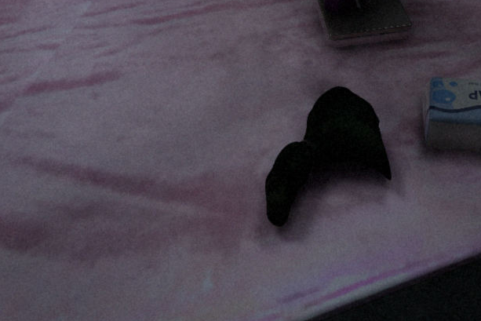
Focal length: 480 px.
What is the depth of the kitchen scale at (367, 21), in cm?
57.6
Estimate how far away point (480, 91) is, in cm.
45.9
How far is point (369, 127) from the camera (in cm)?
42.7
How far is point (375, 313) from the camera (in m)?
1.078
